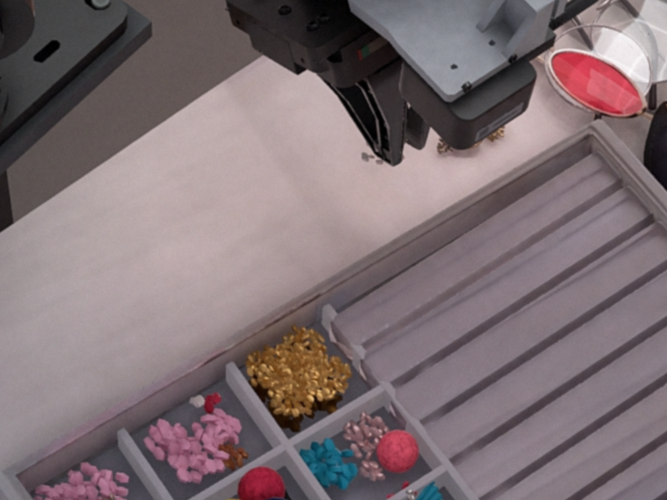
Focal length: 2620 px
### Less than 220 centimeters from the camera: is that where point (435, 403) is? Return a boolean.
true

### Would the red oval sunglasses near (616, 92) be more than 300 centimeters from the camera in this shot? Return a boolean.
false

### Range to point (105, 60)? Answer in a sentence.
I'd say 122.2 centimeters.

### I want to know how far the red oval sunglasses near (616, 92) is from point (600, 126). Tell me briefly.
3.4 centimeters or so.

### So how far away from us is the round clear glasses near (636, 70) in this picture? Tell me briefly.
Somewhere near 123.4 centimeters.

### How far back from the lens is the pink flower jewelry near (182, 449)? Tell me briefly.
Depth: 111.7 centimeters.

